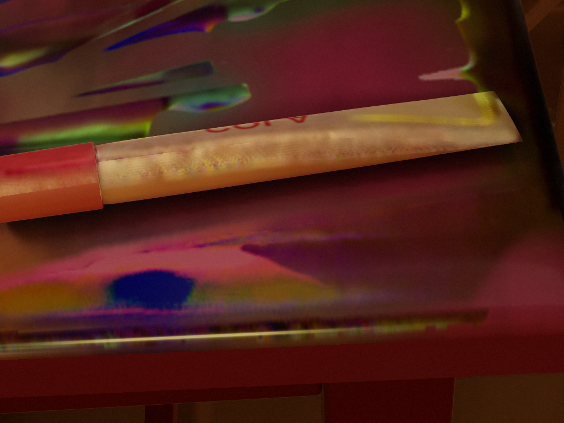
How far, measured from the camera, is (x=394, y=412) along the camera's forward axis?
0.55 metres

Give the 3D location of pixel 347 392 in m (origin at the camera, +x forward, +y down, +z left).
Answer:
(0.539, 0.071, -0.026)

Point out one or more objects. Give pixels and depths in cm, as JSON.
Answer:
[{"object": "cream glue tube", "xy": [135, 173], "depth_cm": 44.5}]

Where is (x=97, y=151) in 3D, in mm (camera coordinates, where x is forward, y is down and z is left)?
(447, -19, 60)

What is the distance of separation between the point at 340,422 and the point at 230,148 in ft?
0.50

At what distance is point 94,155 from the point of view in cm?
44.4

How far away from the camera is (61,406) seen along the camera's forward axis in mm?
552

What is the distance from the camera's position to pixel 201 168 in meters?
0.45

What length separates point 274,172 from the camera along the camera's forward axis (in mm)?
453

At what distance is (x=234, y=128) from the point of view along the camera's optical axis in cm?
45.6

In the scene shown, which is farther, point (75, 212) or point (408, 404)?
point (408, 404)

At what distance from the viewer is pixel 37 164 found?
1.448ft

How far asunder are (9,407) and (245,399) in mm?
94

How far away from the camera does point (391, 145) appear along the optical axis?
0.46 m

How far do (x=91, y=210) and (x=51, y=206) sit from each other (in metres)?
0.01

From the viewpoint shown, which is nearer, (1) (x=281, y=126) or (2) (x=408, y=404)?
(1) (x=281, y=126)
